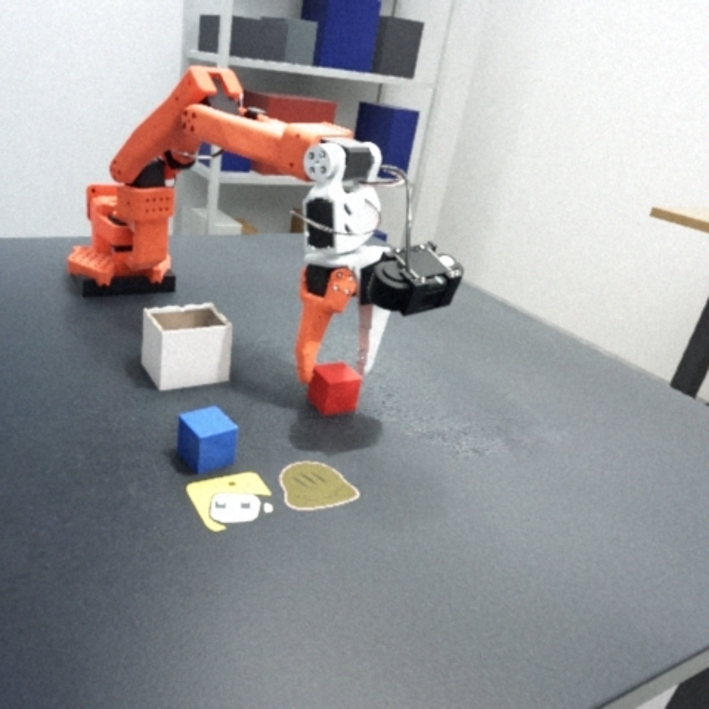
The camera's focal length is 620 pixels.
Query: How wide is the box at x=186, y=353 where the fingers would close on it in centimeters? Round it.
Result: 8 cm.
